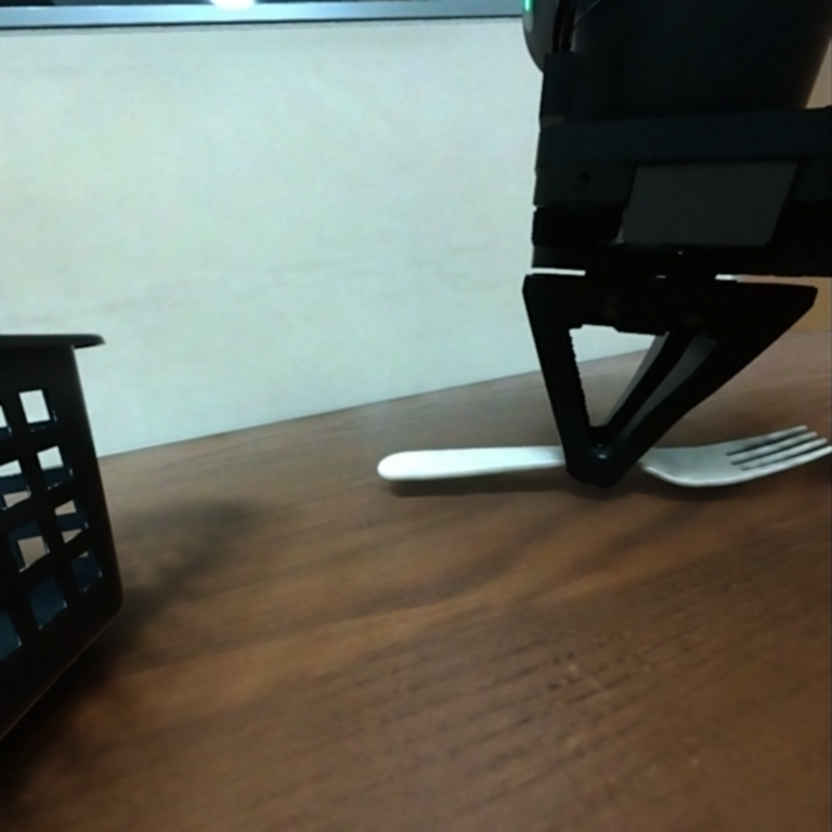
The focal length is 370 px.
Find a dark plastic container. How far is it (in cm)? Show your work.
Pixel: (31, 629)
Edges: (62, 333), (62, 673)
Size in the image = 673 − 333 = 340 px
Physical size ≈ 8.4 cm
Depth = focal length × physical size ÷ size in the image = 370 × 8.4 ÷ 340 = 9.1 cm
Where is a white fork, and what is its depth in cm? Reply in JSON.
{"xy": [685, 460], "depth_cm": 14.2}
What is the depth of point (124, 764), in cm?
7.5
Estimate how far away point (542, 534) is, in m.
0.129
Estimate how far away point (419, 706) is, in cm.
7.7
